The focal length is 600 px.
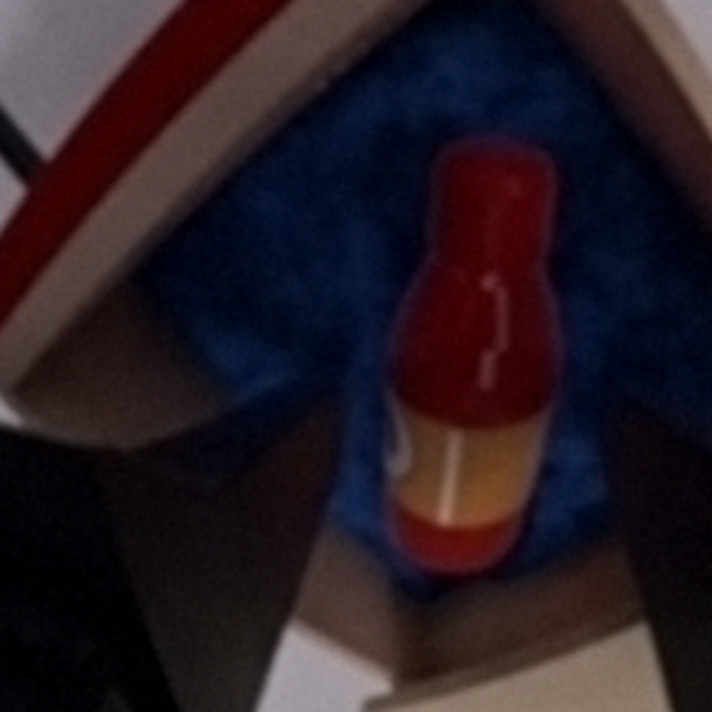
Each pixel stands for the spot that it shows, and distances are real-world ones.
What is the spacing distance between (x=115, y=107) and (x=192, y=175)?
1.2 centimetres

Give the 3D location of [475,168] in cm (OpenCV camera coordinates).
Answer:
(1.5, -2.3, 7.1)

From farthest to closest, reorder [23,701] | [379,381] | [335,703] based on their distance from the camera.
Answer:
[335,703] > [379,381] > [23,701]

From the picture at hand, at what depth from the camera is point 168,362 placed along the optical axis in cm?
12.2

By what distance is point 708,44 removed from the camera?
0.405ft

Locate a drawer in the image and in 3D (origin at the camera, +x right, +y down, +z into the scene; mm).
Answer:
[197, 127], at (-18, -24, 60)

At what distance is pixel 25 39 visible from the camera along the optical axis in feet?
0.471

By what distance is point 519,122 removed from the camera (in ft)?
0.311

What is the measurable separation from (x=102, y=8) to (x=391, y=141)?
0.346 ft

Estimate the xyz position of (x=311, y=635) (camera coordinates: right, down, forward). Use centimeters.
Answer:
(-0.9, 5.7, 11.2)

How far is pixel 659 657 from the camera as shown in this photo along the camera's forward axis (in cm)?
7.2

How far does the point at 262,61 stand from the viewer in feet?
0.183

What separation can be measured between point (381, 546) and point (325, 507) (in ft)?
0.149

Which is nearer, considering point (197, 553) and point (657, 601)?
point (197, 553)

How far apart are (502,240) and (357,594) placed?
88mm

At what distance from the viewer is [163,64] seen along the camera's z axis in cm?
5.7

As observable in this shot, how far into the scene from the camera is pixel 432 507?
101 mm

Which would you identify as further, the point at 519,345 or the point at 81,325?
the point at 81,325
